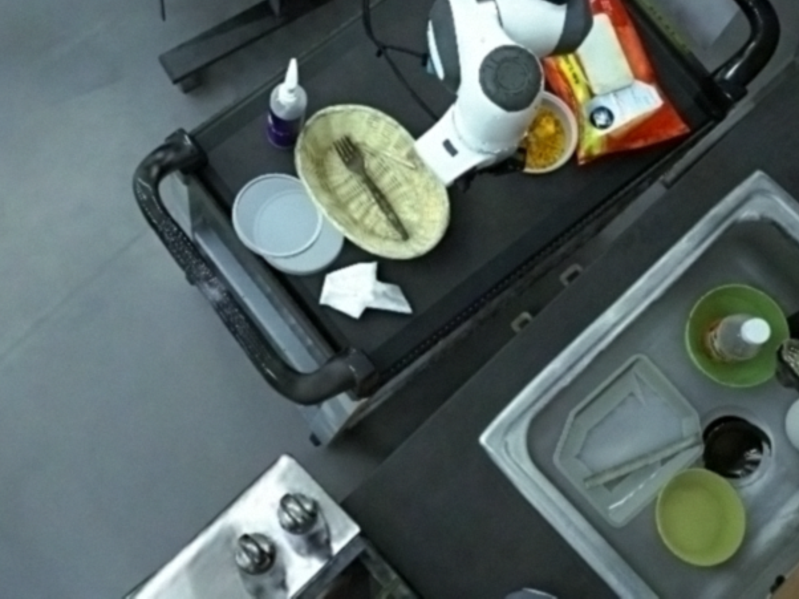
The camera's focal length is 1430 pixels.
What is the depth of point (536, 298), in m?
2.76
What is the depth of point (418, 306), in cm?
191.0
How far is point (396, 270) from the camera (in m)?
1.92
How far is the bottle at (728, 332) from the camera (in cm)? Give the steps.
Physical size ≈ 6.1 cm
Edge pixels: (724, 317), (738, 361)
Apparent size = √((738 - 724)² + (361 - 317)²) = 46 px
Depth = focal length × physical size / apparent size = 1430 × 6.1 / 46 = 189.6 cm
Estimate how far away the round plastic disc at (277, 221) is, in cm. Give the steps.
Physical size ≈ 12.3 cm
Edge pixels: (250, 181), (300, 254)
Apparent size = √((300 - 250)² + (254 - 181)²) = 88 px
Depth = focal length × physical size / apparent size = 1430 × 12.3 / 88 = 199.9 cm
